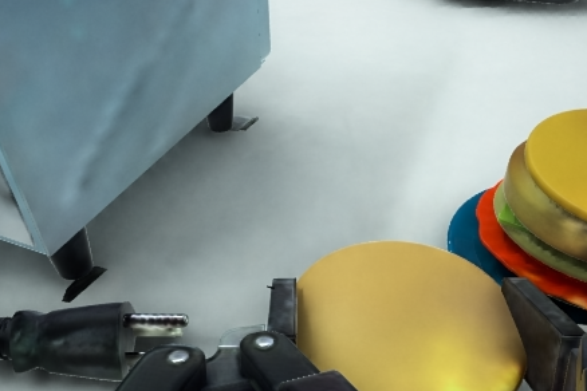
(1) Can you tell me the distance from the gripper's fingers to the burger patty located at 536,202?
A. 19 cm
B. 5 cm
C. 10 cm
Solution: B.
(2) distance from fingertips to the yellow burger slice located at 574,151?
A. 8 cm
B. 12 cm
Solution: A.
